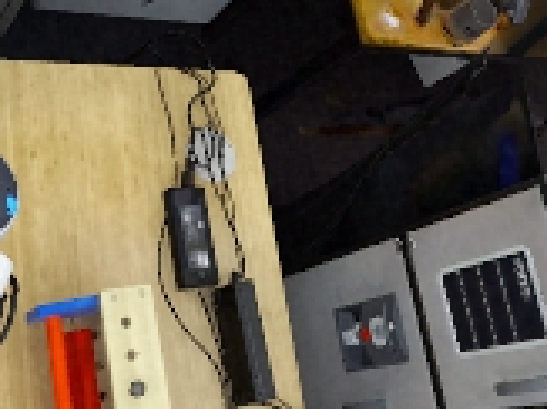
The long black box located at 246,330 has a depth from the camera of one hundred sixteen centimetres.
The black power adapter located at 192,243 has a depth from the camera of one hundred twenty centimetres.
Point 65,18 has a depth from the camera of two hundred eleven centimetres.
